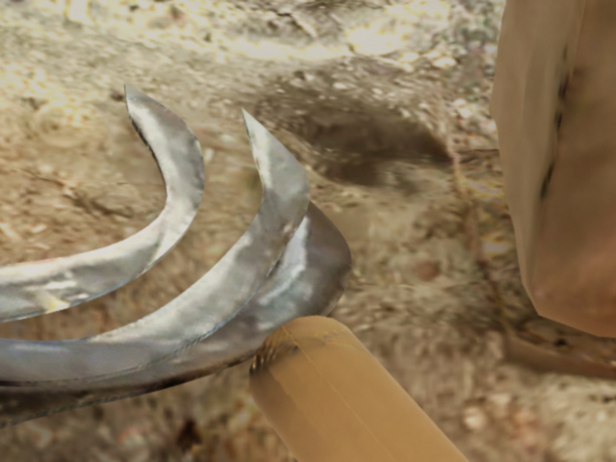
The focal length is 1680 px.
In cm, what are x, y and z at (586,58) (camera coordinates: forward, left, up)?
(55.5, -9.2, 5.7)

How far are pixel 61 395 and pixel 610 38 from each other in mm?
212

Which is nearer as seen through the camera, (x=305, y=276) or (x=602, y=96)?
(x=602, y=96)

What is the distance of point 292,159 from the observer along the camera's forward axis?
2.298ft

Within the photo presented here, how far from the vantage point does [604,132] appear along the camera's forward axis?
563mm

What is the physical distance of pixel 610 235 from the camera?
0.576 m

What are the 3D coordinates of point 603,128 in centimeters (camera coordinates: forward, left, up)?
(56.2, -9.9, 3.4)

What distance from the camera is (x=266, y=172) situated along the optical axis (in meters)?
0.686

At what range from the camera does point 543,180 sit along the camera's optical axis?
592 mm

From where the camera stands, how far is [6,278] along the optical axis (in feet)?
1.957

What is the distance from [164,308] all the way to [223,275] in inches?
1.36

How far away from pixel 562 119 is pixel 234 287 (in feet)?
0.436

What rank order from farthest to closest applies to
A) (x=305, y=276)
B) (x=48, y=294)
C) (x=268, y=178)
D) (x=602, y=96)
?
(x=268, y=178) > (x=305, y=276) > (x=48, y=294) > (x=602, y=96)

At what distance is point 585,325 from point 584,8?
4.65 inches

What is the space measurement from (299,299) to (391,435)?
0.454ft

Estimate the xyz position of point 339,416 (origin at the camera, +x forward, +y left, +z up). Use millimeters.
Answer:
(509, -9, -56)

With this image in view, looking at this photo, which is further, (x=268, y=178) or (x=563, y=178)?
(x=268, y=178)

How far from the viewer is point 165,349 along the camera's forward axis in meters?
0.567

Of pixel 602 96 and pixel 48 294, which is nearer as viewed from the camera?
pixel 602 96

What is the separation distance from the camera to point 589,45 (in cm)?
55.3

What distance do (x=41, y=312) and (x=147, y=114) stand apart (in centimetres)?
15.2

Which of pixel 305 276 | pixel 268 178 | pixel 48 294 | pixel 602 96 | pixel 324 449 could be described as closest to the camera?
pixel 324 449

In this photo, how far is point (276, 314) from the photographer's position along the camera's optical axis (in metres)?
0.611
